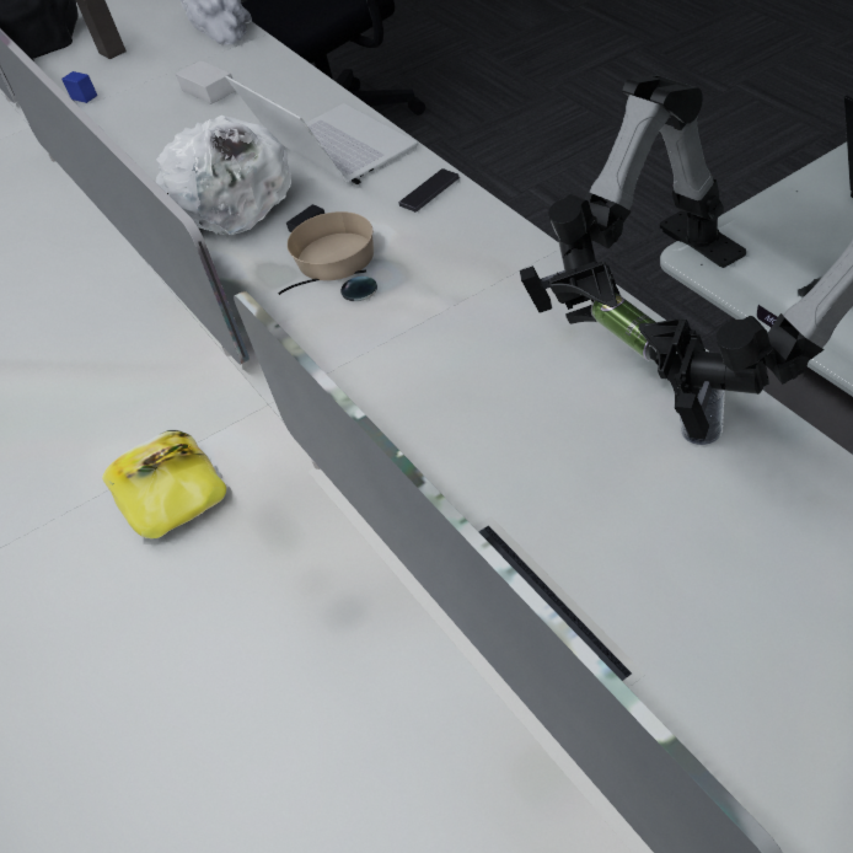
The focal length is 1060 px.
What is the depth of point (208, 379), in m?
2.05
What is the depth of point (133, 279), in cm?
228.7
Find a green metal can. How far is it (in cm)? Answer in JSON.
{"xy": [625, 318], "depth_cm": 170.5}
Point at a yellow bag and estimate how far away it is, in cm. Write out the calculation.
Location: (149, 479)
Edge pixels: (119, 511), (206, 455)
Apparent span = √((206 − 119)² + (511 − 455)²) = 103 px
True span ≈ 16.8 cm
Depth = focal length × true span / apparent span = 1060 × 16.8 / 103 = 172.9 cm
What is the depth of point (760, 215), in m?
2.25
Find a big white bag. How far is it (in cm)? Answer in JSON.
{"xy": [229, 171], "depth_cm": 225.8}
